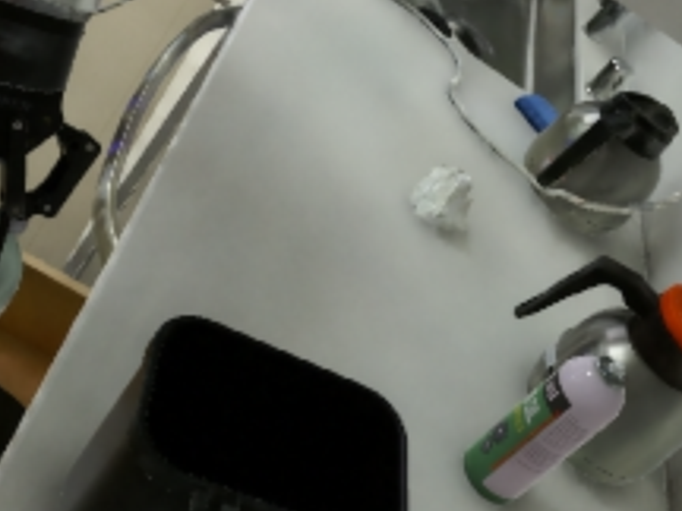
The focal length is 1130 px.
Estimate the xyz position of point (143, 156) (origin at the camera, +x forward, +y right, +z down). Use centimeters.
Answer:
(174.7, -29.9, -15.3)

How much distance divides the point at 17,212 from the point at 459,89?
2.937 ft

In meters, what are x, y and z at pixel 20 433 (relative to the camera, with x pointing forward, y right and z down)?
(0.816, -0.223, 0.124)

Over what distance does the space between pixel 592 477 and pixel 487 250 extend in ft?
0.987

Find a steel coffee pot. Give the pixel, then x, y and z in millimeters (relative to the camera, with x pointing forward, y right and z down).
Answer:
(636, 452), at (1098, 290, 193)

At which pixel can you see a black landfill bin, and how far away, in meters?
[260,436], 0.815 meters

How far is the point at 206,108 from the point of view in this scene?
1179 millimetres

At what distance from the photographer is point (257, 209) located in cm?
111.9

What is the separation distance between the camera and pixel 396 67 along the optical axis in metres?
1.470

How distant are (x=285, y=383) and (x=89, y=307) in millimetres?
223

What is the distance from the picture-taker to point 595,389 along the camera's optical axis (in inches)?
37.16

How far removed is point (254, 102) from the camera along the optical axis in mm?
1235

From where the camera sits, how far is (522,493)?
1.068 m

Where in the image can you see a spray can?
(544, 430)

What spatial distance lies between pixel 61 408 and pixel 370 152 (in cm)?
56.4

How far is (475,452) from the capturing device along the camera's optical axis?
103.5 cm

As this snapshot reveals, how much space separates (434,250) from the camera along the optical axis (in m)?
1.247
